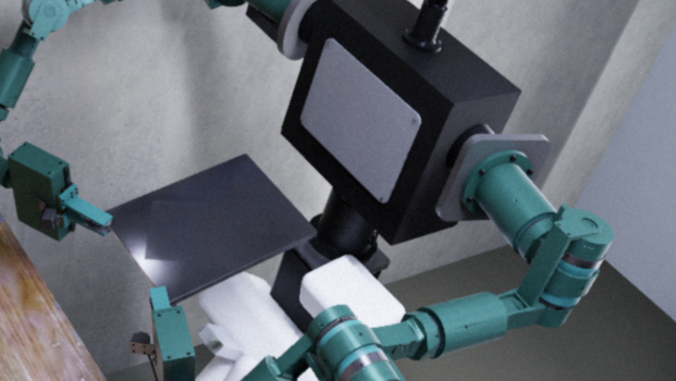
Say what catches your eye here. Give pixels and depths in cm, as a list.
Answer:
- rectangular panel (255, 217): 155.6 cm

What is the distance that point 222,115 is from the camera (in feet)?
7.475

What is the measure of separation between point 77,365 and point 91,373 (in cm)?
2.8

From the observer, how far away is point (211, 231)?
60.02 inches

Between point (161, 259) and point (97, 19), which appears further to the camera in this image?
point (97, 19)

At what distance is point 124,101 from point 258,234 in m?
0.681

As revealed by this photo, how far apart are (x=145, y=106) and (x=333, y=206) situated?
63.9 cm

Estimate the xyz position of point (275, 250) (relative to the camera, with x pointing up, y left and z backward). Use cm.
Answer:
(-9.6, 9.9, -151.0)

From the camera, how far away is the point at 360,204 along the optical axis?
157.6 centimetres

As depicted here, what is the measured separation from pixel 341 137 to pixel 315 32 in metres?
0.182

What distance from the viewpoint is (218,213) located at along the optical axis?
5.094 feet

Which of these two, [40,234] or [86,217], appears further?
[40,234]

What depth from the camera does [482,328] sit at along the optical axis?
4.002ft

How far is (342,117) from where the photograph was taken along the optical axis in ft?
5.133

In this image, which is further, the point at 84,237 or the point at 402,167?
the point at 84,237

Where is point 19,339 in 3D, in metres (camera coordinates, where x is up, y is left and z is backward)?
(-0.244, 0.524, -1.556)

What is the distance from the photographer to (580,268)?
125.2cm

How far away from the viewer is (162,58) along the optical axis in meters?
2.049
